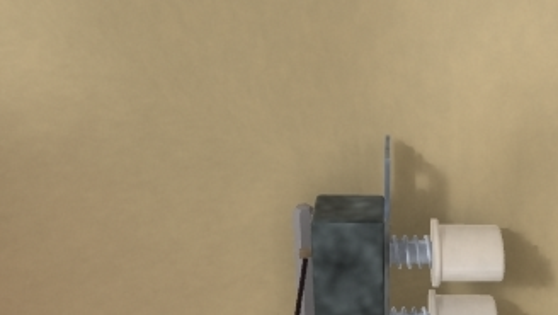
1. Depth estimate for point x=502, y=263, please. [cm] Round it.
That's 16 centimetres.
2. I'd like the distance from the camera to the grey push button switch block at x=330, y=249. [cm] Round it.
It's 16 centimetres away.
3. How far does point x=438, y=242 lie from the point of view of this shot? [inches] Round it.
6 inches.
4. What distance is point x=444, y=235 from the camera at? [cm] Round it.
16 centimetres, roughly.
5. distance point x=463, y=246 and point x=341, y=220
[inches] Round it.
Around 1 inch.
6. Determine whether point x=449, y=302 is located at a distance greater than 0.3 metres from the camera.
no
